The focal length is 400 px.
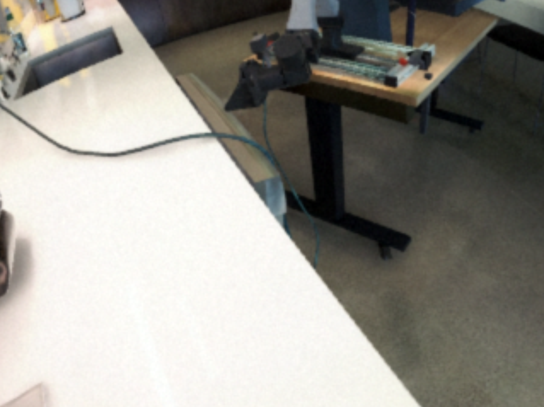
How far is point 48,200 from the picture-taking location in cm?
67.3

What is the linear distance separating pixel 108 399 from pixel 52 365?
0.329 feet

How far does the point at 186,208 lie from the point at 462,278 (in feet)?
3.98

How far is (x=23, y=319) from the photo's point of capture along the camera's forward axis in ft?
1.56

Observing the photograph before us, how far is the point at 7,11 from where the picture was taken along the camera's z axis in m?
1.40

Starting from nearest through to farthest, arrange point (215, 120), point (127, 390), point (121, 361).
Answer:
point (127, 390) < point (121, 361) < point (215, 120)

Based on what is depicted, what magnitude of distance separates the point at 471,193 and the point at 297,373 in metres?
1.65

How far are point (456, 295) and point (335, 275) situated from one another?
0.47 meters

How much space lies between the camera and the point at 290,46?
2.536 ft

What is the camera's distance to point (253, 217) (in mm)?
559

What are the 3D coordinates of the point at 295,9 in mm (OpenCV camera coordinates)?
(45, -436, 836)

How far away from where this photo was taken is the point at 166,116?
2.708 ft

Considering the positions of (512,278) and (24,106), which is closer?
(24,106)

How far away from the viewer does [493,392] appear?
3.466ft

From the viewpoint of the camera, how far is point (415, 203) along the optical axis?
5.725 feet

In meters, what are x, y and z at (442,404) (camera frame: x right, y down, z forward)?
(0.522, 0.629, 1.071)

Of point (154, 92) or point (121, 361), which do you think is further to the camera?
point (154, 92)
